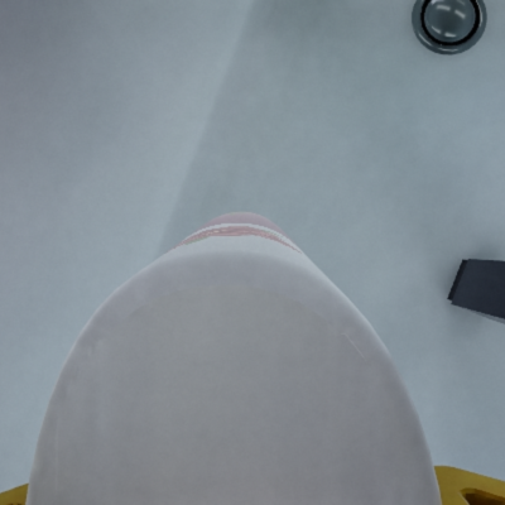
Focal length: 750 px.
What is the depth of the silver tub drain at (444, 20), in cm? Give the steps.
Actual size ≈ 4.3 cm
Opposite edges: (424, 20), (474, 20)
Size in the image = 474 - 424 = 50 px
Distance from the camera = focal length * actual size / size in the image = 750 * 4.3 / 50 = 64.5 cm
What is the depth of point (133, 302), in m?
0.064
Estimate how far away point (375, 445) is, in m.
0.061
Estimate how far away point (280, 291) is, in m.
0.062
